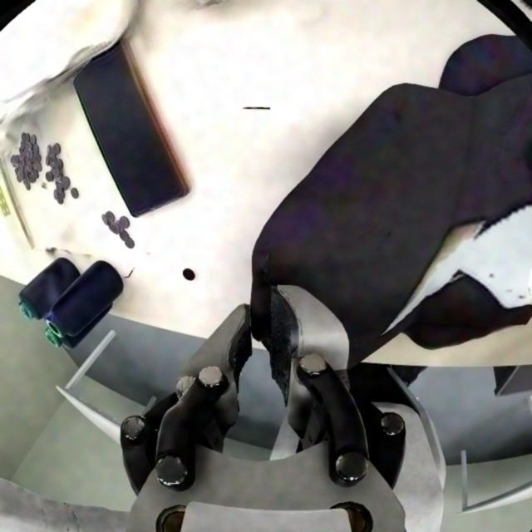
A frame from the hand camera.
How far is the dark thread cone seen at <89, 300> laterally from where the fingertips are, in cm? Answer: left 20.4
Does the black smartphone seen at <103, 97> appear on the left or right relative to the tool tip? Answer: left
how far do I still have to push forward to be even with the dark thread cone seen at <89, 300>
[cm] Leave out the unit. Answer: 10.7
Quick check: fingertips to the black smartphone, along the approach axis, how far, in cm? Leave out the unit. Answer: 13.7
